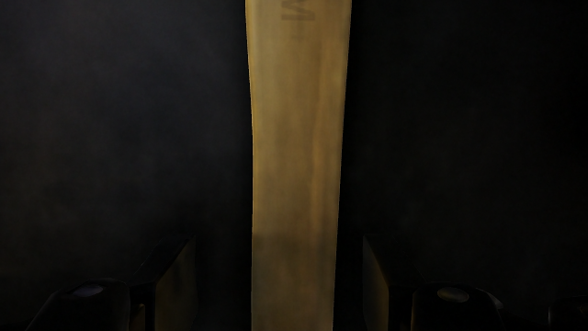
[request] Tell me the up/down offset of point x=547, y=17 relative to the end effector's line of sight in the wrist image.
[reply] 6.3 centimeters up.
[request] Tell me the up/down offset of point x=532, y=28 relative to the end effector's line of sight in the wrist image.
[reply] 6.0 centimeters up.
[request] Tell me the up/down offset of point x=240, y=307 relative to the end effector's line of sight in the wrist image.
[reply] 1.3 centimeters down.
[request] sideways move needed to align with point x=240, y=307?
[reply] 1.1 centimeters to the left.
